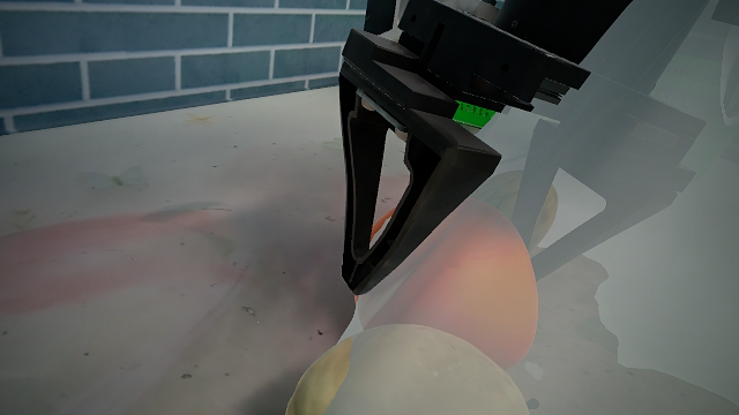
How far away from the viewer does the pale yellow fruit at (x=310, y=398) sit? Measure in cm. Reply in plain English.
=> It's roughly 13.5 cm from the lens.
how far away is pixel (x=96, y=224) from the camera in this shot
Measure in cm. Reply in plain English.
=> Estimated at 29.5 cm.
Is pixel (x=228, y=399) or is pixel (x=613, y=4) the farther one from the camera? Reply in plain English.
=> Pixel (x=228, y=399).
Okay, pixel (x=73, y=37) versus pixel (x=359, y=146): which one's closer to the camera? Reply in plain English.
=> That would be pixel (x=359, y=146).
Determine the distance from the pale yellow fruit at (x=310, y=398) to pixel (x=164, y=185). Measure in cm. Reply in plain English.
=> Estimated: 25.7 cm.
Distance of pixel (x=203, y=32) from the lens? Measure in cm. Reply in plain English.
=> It's about 52.3 cm away.
